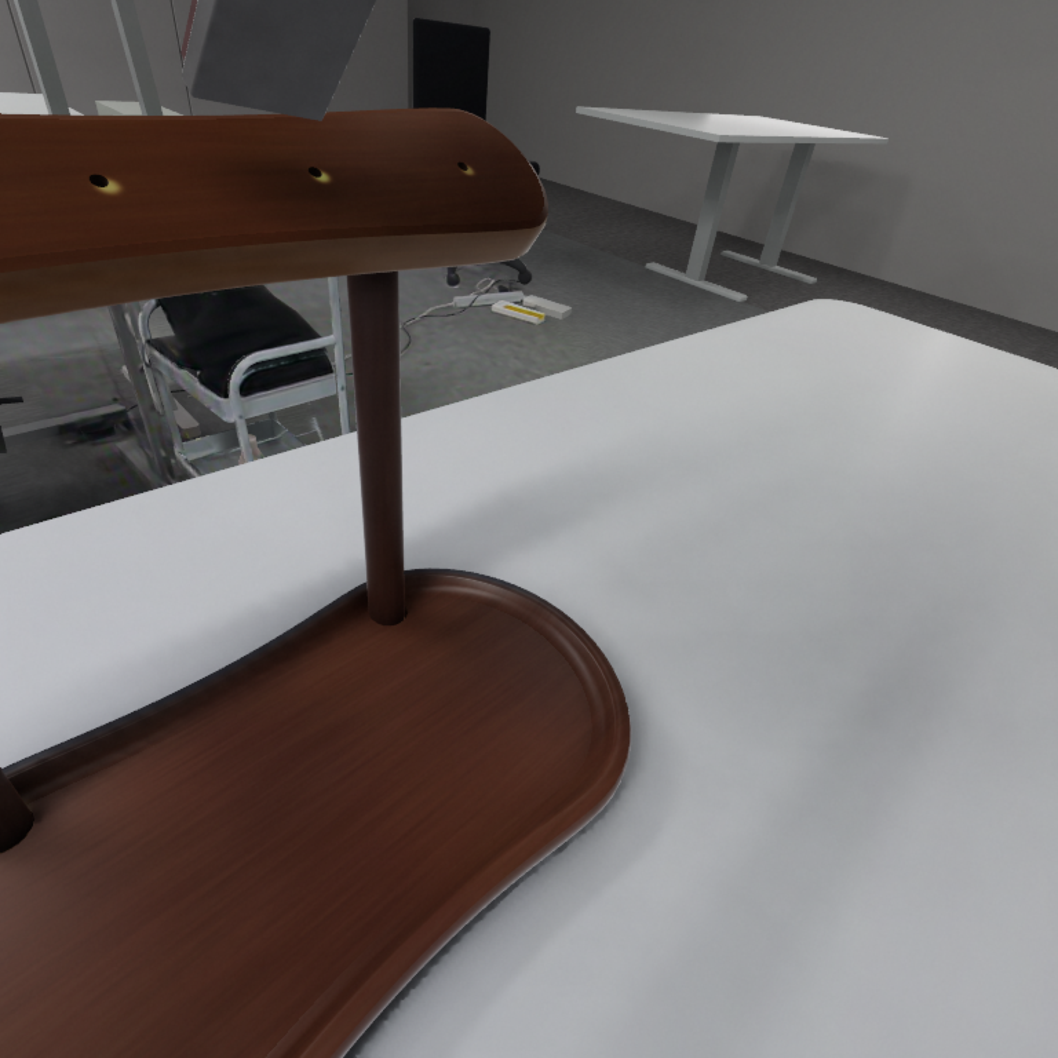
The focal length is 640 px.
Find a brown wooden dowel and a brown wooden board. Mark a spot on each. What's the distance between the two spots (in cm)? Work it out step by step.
Brown wooden dowel: pixel (386, 482), depth ~ 22.4 cm
Brown wooden board: pixel (451, 204), depth ~ 17.3 cm
Difference across the image ~ 7.7 cm
Depth difference = 22.4 - 17.3 = 5.1 cm
Total distance = sqrt(difference across the image**2 + depth difference**2) = sqrt(7.7**2 + 5.1**2) = 9.2 cm
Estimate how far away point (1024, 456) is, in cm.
48.6
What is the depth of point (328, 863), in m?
0.188
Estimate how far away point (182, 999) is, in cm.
15.9
